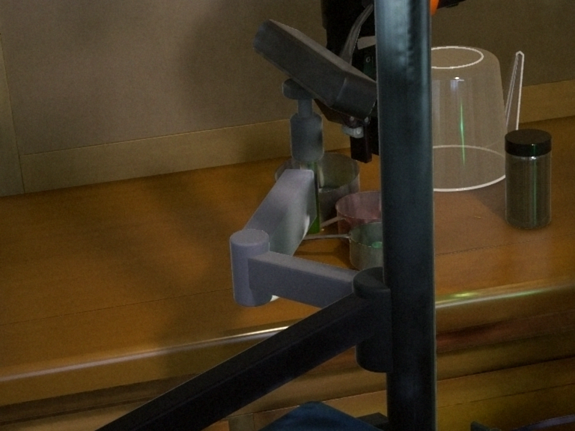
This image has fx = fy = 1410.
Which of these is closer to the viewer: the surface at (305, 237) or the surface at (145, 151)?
surface at (305, 237)
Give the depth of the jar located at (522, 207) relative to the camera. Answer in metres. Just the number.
1.32
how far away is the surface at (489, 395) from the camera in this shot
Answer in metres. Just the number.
1.31
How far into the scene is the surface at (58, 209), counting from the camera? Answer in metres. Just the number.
1.46
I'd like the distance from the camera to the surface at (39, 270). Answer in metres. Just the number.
1.32
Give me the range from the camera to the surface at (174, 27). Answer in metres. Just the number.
1.48
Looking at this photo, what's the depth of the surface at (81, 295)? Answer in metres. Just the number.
1.26
